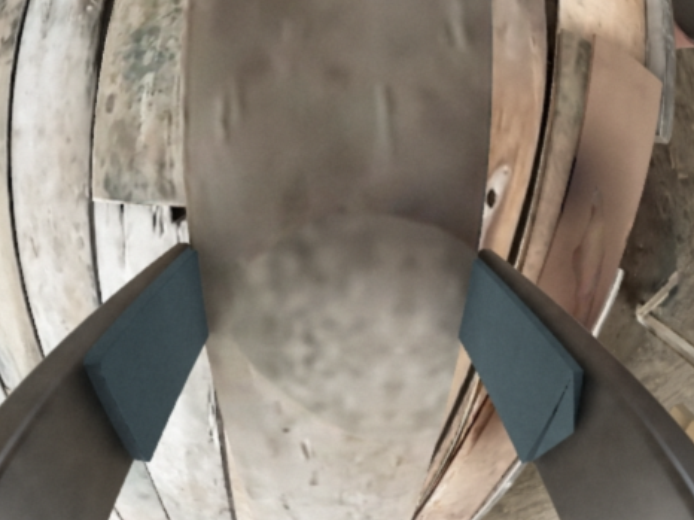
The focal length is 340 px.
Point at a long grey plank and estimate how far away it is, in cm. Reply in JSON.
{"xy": [326, 39], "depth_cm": 5.3}
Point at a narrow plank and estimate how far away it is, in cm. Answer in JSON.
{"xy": [578, 78], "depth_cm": 13.1}
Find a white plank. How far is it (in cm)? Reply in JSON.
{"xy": [72, 257], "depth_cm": 16.7}
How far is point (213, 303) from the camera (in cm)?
7.5
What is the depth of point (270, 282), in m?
0.073
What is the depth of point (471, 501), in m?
0.257
